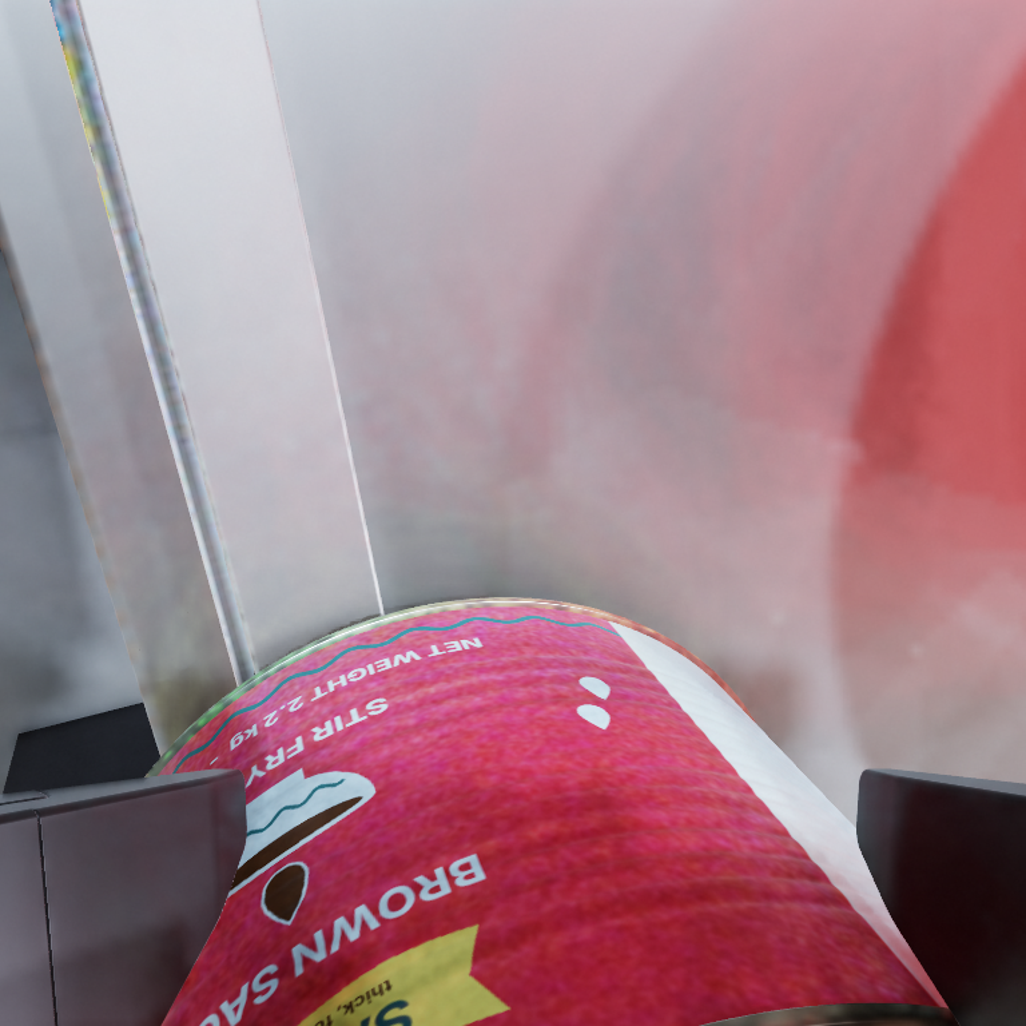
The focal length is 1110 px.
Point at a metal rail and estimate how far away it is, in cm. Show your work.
Location: (182, 263)
Opposite edges: (143, 343), (319, 294)
Size in the image = √((319 - 143)² + (343 - 294)²) = 183 px
Actual size ≈ 3.3 cm
Distance = focal length · actual size / size in the image = 1110 · 3.3 / 183 = 20.0 cm
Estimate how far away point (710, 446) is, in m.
0.253
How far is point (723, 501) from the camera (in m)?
0.259
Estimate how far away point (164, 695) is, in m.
0.240
